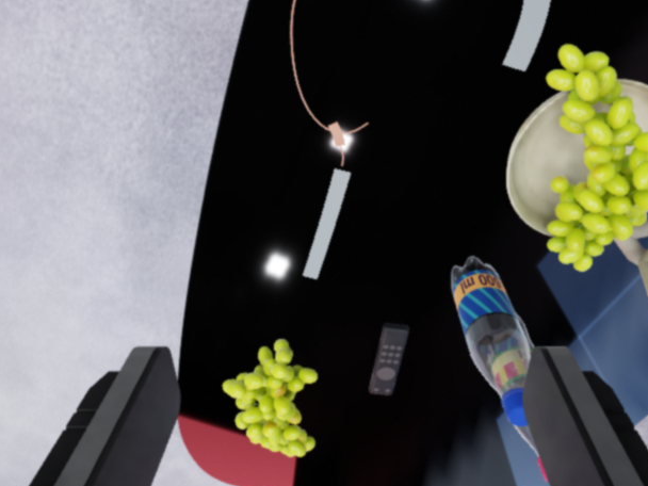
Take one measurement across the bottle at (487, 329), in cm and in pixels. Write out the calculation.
True span: about 6.2 cm
Edge pixels: (465, 340), (517, 317)
Apparent span = sqrt((517 - 465)^2 + (340 - 317)^2) = 57 px
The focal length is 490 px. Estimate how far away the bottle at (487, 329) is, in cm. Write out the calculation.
Distance = focal length * true span / apparent span = 490 * 6.2 / 57 = 53.3 cm
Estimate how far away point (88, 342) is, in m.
1.221
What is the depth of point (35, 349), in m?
1.229
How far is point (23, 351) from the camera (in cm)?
123.3
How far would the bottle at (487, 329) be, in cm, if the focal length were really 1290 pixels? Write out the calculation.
Distance = focal length * true span / apparent span = 1290 * 6.2 / 57 = 140.3 cm
